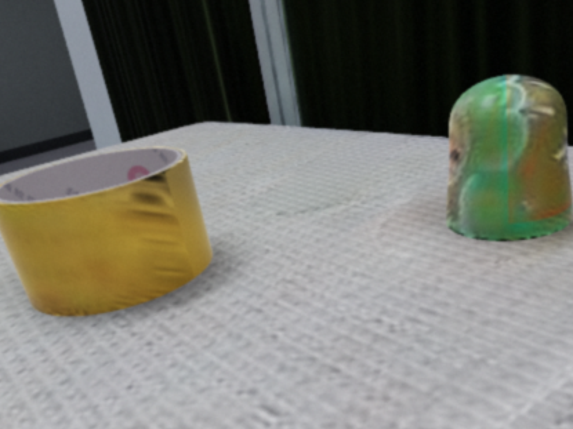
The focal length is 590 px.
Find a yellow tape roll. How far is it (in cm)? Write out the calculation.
Pixel: (120, 250)
Edge pixels: (11, 256), (201, 207)
Apparent size = √((201 - 11)² + (256 - 207)²) = 196 px
Real size ≈ 8.1 cm
Distance from the camera = focal length × real size / apparent size = 590 × 8.1 / 196 = 24.4 cm
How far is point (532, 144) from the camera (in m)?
0.24
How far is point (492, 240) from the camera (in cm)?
26.1
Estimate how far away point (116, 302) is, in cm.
24.7
